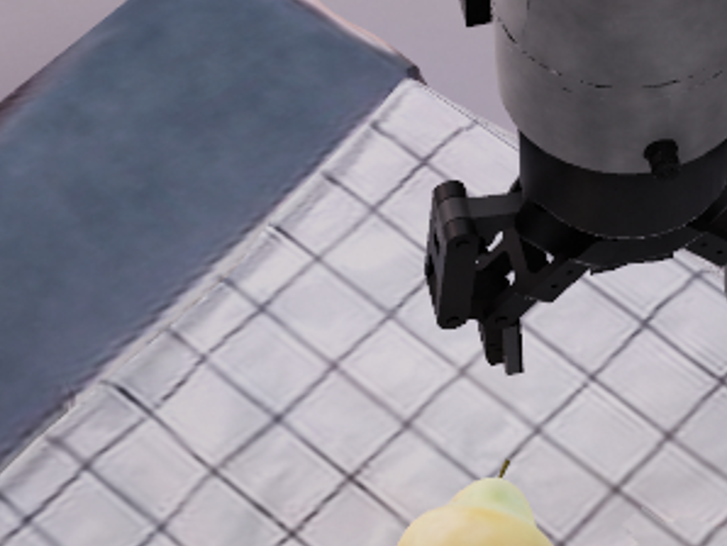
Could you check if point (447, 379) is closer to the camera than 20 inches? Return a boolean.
false
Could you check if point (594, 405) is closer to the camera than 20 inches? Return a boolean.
false
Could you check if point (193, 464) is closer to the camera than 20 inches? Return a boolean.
false
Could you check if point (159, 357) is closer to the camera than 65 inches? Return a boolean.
true
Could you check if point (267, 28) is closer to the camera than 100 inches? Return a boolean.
true
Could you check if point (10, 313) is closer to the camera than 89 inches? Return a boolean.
true
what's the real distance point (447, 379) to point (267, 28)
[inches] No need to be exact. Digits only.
9
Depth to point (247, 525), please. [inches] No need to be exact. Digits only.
45
